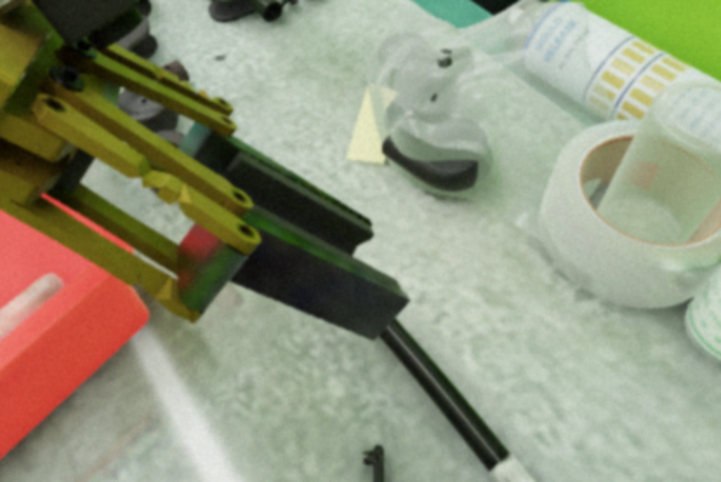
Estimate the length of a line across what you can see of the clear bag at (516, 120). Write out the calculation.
True size ~ 16.0 cm
Endpoints: (382, 144), (613, 104)
Size in the image = sqrt((613 - 382)**2 + (144 - 104)**2) = 234 px
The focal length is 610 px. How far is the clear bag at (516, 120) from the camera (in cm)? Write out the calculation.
Depth = focal length * true size / size in the image = 610 * 16.0 / 234 = 41.7 cm
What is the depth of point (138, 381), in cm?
36.2
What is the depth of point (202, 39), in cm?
54.5
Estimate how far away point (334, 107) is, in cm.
48.1
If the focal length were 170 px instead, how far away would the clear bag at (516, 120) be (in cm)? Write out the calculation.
Depth = focal length * true size / size in the image = 170 * 16.0 / 234 = 11.6 cm
